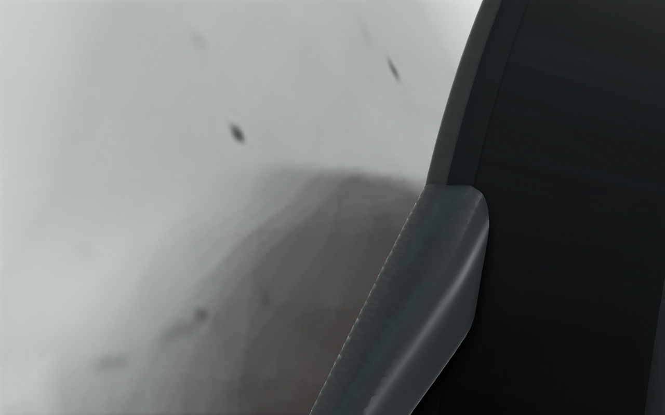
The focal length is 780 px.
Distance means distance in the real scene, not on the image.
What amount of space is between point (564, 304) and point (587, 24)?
0.137 feet

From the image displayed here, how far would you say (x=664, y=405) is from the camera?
0.104 meters

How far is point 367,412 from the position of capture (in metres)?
0.094

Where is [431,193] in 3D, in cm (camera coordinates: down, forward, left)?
(-0.2, 11.0, -1.4)

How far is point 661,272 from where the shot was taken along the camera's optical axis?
0.105m

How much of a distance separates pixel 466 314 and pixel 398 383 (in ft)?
0.049

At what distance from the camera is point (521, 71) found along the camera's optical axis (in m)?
0.113

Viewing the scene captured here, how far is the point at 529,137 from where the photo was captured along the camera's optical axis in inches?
4.33

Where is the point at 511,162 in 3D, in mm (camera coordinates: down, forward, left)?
(-6, 110, -25)

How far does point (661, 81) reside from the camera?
0.111 meters

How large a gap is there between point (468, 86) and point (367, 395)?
47mm

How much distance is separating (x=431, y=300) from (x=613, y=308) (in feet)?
0.084

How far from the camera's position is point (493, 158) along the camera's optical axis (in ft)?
0.361

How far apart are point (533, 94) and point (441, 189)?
0.019 m

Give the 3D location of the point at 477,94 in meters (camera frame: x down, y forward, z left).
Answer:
(-0.016, 0.113, -0.021)

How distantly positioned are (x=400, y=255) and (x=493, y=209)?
15mm

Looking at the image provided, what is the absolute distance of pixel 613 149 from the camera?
10.8cm

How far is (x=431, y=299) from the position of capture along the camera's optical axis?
0.101 m
